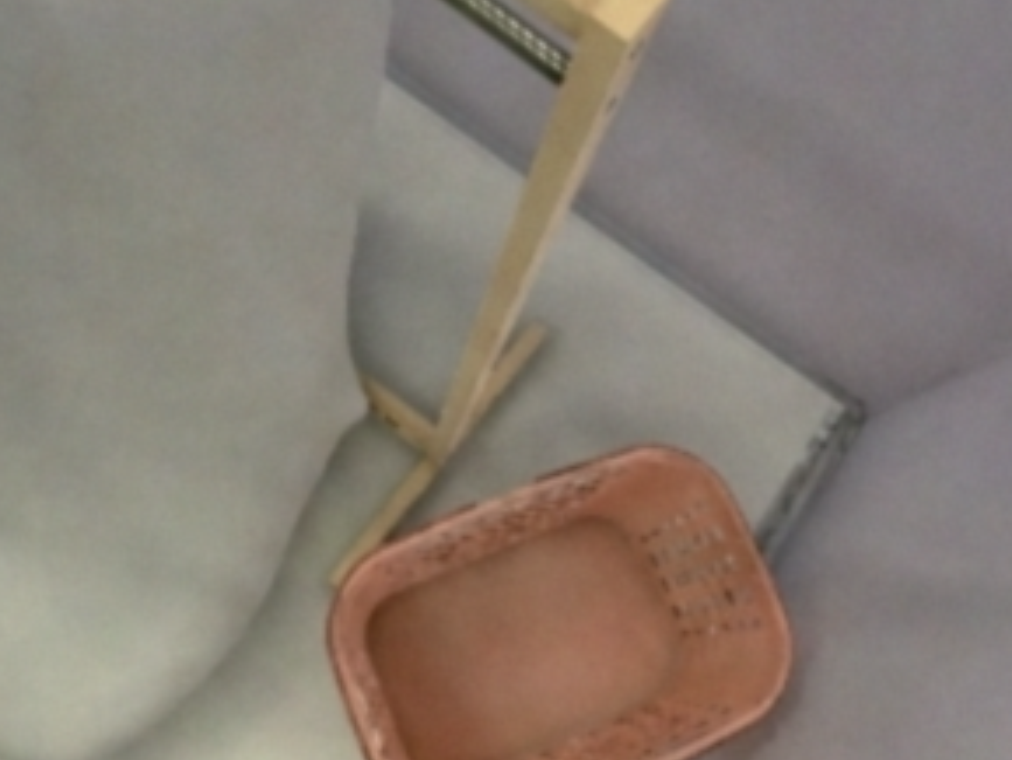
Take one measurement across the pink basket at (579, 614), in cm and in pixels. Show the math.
Actual size ≈ 29.6 cm
Opposite edges: (354, 735), (763, 553)
Size in pixels = √((763 - 354)² + (735 - 553)²) = 448 px
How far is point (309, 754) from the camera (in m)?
0.795
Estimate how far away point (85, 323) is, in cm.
65.5
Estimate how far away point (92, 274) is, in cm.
62.3
